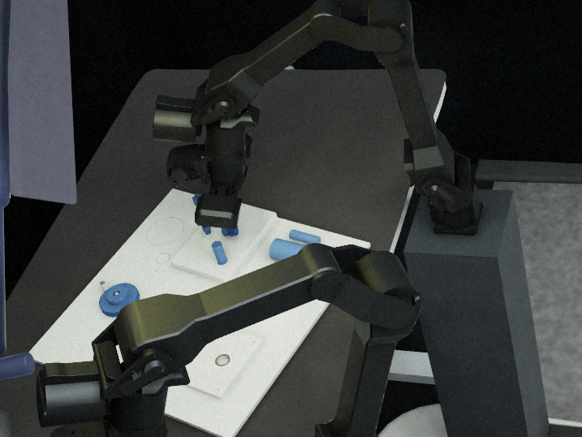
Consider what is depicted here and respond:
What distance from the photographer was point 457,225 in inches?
70.64

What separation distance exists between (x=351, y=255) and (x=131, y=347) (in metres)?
0.254

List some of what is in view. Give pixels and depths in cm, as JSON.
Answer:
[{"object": "light stand", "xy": [17, 68], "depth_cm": 107.6}]

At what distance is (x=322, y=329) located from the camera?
5.679 ft

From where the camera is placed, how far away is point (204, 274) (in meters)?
1.843

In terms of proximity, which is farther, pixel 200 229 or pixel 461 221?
pixel 200 229

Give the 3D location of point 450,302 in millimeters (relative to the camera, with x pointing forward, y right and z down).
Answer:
(1858, 241, 127)

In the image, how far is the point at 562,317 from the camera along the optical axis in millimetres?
2643

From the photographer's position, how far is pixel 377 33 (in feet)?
5.092

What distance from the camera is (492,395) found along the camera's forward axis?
6.531ft

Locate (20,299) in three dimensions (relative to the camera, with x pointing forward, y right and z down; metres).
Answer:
(1.922, -0.427, 0.128)

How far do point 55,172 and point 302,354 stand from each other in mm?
728

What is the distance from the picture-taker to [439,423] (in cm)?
229.8

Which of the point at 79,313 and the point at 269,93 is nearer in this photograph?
the point at 79,313

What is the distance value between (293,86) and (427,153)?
51.3 cm

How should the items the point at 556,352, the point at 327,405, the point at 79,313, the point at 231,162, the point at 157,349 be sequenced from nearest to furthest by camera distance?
the point at 157,349 < the point at 327,405 < the point at 231,162 < the point at 79,313 < the point at 556,352

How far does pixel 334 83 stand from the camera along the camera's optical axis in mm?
2144

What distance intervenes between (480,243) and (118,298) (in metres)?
0.546
